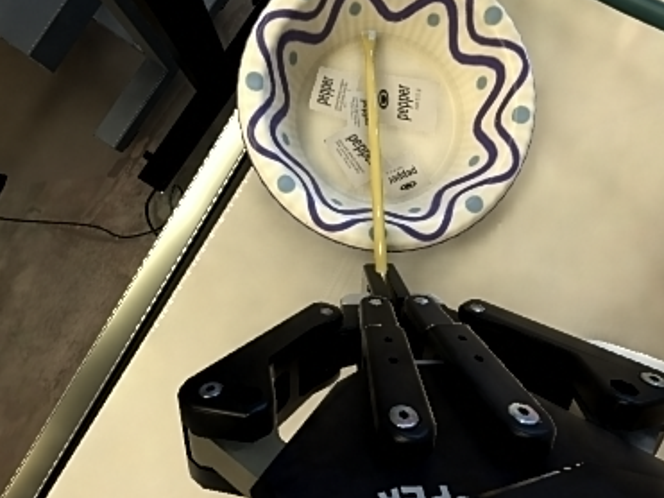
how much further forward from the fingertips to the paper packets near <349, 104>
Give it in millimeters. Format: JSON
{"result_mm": 62}
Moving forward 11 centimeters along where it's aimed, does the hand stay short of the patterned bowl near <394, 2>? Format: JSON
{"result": false}
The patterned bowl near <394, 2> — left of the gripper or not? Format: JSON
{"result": false}
